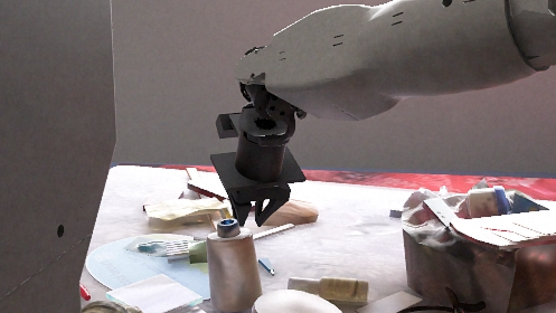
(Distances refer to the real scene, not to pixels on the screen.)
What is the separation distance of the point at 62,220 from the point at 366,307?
0.518 metres

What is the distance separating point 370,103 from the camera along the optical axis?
751mm

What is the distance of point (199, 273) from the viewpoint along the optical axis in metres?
0.979

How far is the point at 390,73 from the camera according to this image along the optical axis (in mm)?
691

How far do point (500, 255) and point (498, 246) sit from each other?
0.013 m

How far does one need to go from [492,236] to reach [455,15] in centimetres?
32.8

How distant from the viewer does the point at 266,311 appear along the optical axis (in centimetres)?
74.4

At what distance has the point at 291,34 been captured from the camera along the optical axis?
0.785m

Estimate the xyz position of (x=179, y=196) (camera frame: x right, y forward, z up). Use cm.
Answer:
(-16.3, 126.2, -6.6)

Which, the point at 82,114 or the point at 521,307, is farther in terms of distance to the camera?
the point at 521,307

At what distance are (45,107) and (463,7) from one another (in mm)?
356

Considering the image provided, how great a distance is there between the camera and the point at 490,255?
0.844 m

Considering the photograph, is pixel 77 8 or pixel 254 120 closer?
pixel 77 8

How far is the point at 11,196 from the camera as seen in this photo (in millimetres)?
399

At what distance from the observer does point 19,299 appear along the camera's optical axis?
414mm

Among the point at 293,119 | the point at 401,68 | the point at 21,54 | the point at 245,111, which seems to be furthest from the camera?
the point at 245,111

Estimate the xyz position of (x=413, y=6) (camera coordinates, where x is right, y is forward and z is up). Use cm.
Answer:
(11.9, 66.5, 13.2)
